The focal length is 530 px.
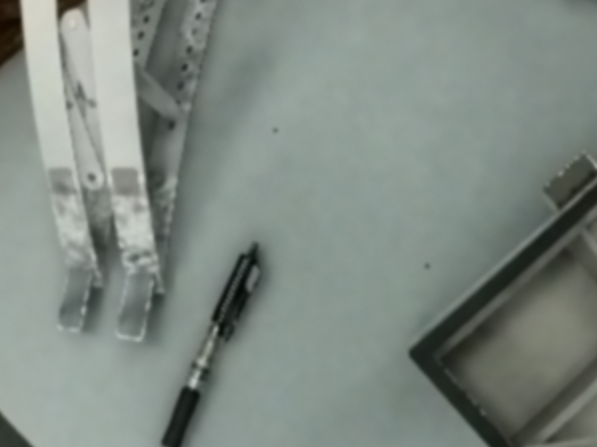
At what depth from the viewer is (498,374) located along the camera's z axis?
196mm

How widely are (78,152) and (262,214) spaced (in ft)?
0.374

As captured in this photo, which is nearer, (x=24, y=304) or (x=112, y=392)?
(x=112, y=392)

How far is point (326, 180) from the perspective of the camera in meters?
0.309

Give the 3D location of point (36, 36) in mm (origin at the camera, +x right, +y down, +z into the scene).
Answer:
(-142, -103, 250)

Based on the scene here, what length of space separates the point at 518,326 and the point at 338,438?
0.130 metres

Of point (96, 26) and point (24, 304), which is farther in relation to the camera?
point (24, 304)

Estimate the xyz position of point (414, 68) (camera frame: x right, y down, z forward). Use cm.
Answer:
(6.9, -9.9, 31.6)

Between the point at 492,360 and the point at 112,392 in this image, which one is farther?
the point at 112,392

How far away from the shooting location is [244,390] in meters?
0.291

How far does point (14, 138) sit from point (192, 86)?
0.491 feet

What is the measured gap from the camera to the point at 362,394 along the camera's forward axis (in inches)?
10.99

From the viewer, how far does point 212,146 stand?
0.327m

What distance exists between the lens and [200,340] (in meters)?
0.302

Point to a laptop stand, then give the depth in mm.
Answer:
[108,154], 274 mm

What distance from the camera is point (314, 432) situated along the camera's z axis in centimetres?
27.9

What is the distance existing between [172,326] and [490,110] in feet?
0.760

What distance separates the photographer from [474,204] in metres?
0.291
